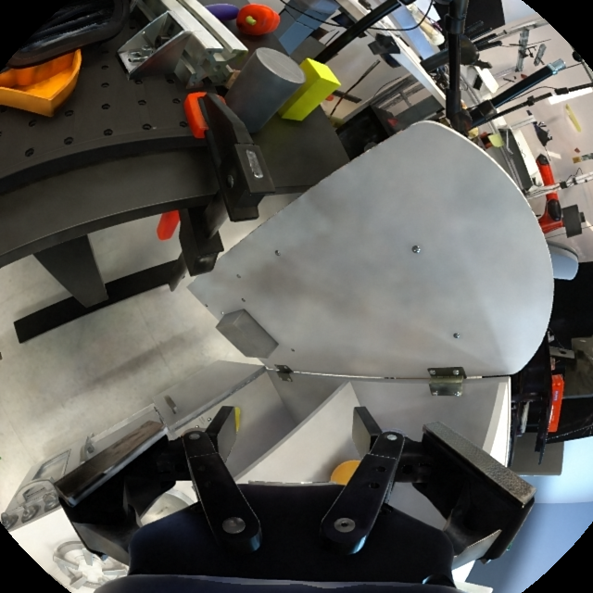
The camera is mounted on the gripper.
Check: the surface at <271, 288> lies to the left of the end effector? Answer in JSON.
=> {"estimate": true}
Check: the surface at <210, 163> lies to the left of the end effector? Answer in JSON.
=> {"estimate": true}
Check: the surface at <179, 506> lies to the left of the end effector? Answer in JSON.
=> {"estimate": true}
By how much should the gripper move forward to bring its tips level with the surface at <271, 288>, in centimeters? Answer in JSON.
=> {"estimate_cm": 16.8}
